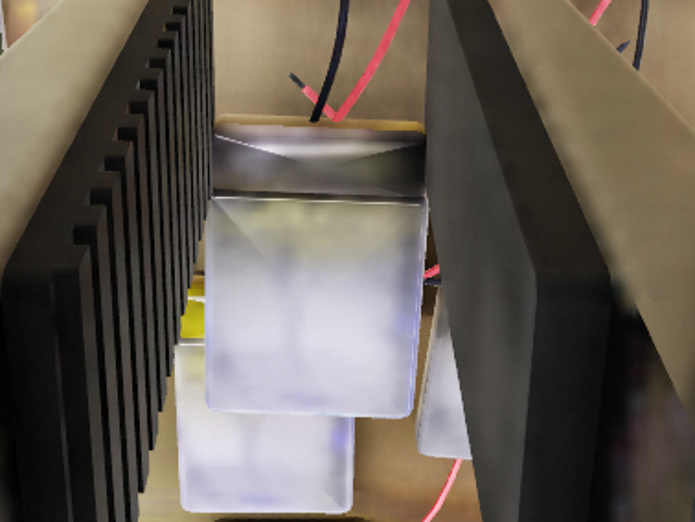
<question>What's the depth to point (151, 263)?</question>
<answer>2.9in</answer>
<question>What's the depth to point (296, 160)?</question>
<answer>4.4in</answer>
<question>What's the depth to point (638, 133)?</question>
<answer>2.6in</answer>
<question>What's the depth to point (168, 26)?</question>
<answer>3.4in</answer>
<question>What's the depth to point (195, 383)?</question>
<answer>5.6in</answer>
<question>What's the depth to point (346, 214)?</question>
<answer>4.5in</answer>
